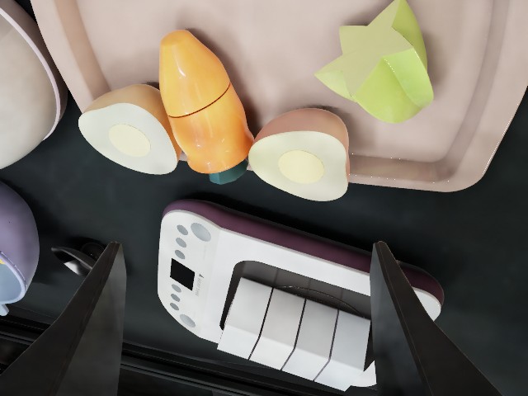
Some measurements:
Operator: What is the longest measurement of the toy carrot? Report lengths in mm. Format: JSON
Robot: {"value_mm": 82}
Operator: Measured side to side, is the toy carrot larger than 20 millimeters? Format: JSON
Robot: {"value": true}
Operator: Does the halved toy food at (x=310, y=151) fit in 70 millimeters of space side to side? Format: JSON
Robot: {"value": true}
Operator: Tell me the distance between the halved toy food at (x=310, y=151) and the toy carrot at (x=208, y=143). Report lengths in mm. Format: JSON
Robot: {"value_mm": 49}
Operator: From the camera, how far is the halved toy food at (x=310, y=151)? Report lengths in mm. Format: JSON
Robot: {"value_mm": 273}
